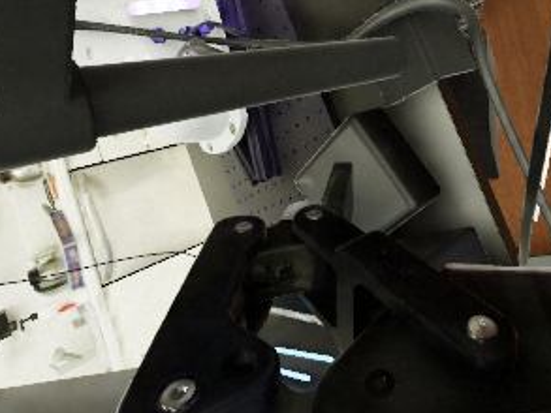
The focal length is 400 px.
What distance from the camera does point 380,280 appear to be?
0.278 ft

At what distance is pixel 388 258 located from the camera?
0.089m

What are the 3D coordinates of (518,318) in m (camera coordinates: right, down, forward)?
(0.049, 0.022, 0.077)

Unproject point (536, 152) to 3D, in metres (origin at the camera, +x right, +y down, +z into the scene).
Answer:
(0.074, -0.014, 0.098)

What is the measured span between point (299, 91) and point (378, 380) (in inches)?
8.36

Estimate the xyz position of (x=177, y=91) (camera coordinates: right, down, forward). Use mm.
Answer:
(-46, -61, 214)

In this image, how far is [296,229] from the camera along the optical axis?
0.380ft

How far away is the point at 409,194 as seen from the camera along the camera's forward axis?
311 mm

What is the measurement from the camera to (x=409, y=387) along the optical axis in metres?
0.070

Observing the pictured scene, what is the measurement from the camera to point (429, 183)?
32.7cm

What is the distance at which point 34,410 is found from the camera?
16.29 inches

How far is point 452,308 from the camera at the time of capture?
74mm

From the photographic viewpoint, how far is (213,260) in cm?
10.5
